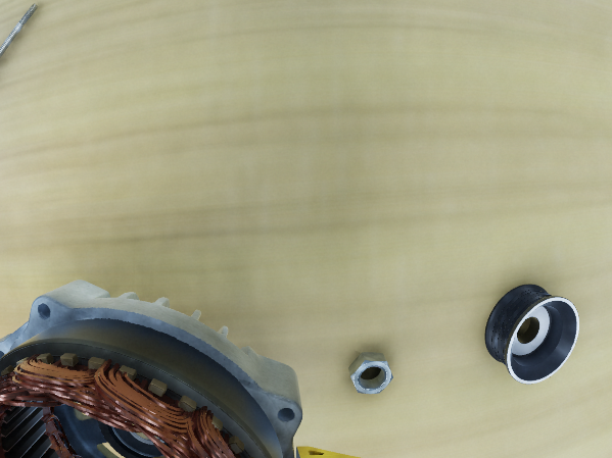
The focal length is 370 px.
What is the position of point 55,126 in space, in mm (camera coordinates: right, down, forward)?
(-147, -59, 179)

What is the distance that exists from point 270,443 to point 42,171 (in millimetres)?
194

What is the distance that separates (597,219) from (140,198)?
289 millimetres

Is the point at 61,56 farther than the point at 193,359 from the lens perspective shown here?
Yes

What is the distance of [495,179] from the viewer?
194 millimetres

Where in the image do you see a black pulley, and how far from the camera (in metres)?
[550,311], 0.196 metres

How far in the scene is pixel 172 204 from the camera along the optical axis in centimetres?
18.9

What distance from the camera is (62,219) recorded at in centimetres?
18.8

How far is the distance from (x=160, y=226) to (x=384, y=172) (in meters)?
0.123

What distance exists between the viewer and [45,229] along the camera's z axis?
188mm

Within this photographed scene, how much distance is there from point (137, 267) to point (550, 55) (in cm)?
28.3

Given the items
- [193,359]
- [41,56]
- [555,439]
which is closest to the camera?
[193,359]

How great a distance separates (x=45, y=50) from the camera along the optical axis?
0.171 m

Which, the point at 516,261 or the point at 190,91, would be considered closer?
the point at 190,91

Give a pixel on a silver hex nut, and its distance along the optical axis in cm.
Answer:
[376,361], 19.5 cm

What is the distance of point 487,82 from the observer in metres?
0.186

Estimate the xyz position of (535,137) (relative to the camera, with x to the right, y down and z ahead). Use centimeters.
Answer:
(13.9, -5.4, 19.2)

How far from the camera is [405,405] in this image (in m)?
0.213

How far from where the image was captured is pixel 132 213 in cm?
18.9
